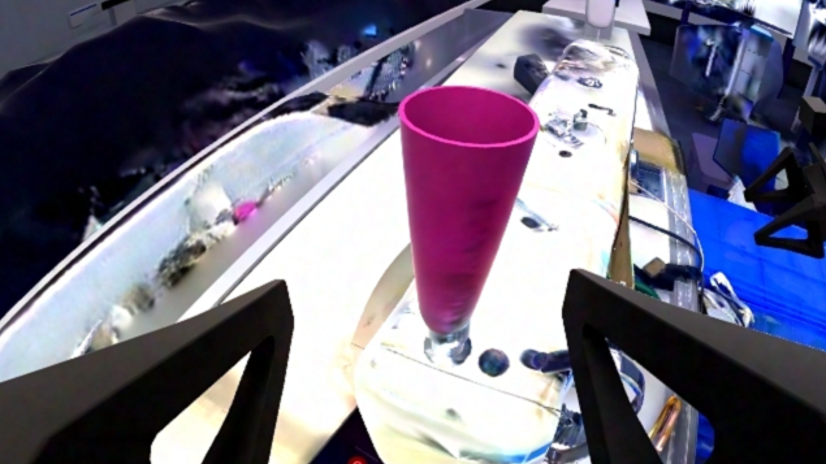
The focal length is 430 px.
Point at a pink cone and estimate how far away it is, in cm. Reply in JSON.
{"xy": [446, 206], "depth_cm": 10.7}
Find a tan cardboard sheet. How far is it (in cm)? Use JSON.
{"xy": [662, 148], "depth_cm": 77.8}
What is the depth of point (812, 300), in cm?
72.4
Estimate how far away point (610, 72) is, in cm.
44.9
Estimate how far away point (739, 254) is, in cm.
86.1
